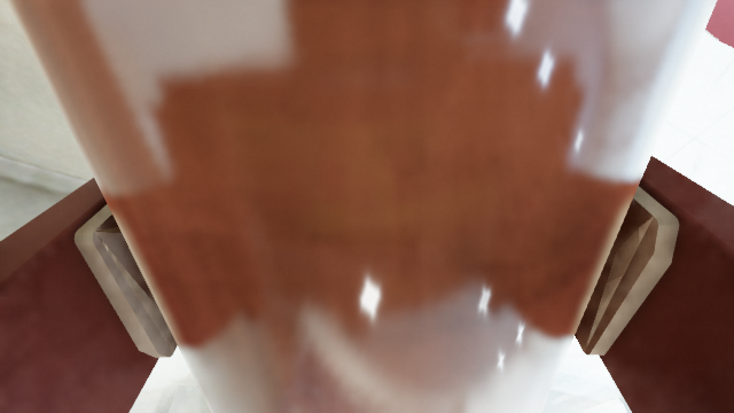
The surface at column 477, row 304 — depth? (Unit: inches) It's 1 in away.
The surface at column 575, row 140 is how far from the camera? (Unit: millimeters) Somewhere near 21 mm.
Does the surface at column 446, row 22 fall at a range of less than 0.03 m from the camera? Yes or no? Yes
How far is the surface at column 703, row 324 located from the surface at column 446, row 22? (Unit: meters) approx 0.04 m
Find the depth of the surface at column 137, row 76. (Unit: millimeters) It's roughly 20 mm from the lens.
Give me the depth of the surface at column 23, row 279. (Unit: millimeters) Roughly 30 mm.
